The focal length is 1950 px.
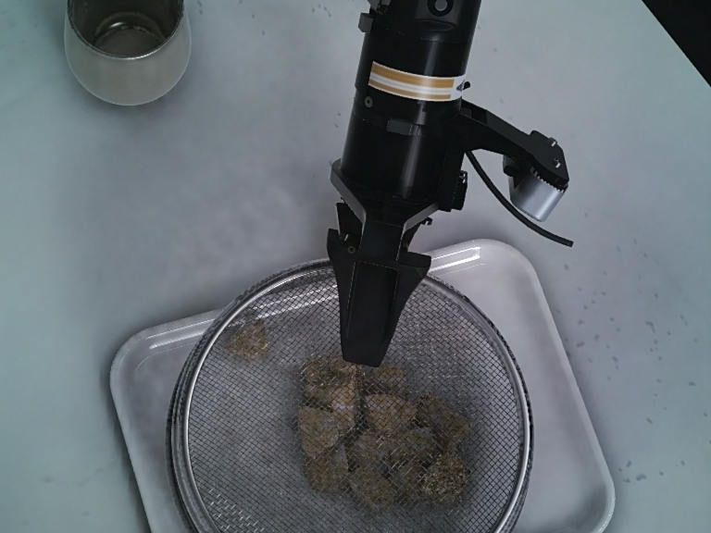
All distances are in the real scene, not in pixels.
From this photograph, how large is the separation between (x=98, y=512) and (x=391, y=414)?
0.575ft

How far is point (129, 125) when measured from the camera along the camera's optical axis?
1192 mm

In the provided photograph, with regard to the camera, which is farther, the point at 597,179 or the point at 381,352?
the point at 597,179

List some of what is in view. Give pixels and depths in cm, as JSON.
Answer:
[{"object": "silver sieve", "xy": [195, 515], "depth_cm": 105.2}]

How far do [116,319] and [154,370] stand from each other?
0.130 feet

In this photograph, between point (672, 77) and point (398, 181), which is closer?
point (398, 181)

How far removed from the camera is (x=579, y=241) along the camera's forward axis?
3.899ft

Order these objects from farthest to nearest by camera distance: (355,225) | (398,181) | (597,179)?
(597,179) > (355,225) > (398,181)

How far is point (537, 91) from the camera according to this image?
48.10 inches

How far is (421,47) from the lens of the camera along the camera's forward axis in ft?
3.317

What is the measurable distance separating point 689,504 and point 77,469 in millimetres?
355

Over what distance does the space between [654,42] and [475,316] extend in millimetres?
265

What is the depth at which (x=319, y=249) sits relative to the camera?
3.850 feet

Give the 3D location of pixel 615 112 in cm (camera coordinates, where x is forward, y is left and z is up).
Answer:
(122.1, -16.2, 9.6)

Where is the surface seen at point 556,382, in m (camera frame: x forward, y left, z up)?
(1.148, -0.119, -0.068)

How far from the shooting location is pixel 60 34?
1.210 m

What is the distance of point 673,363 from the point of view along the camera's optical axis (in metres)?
1.165

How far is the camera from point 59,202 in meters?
1.171
